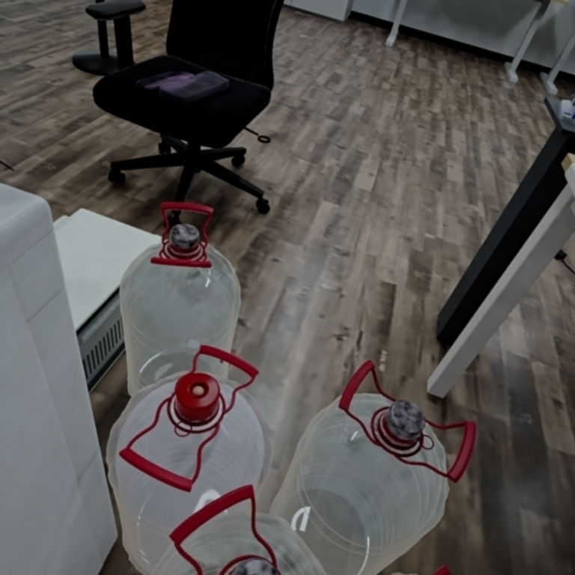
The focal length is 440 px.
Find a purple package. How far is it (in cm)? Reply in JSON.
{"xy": [204, 84], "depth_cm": 155.4}
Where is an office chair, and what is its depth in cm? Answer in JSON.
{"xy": [212, 25], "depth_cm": 169.7}
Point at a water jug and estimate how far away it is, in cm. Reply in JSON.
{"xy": [189, 463], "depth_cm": 62.2}
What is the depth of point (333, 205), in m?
2.053
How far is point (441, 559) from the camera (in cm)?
101.9
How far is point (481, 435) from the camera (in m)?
1.288
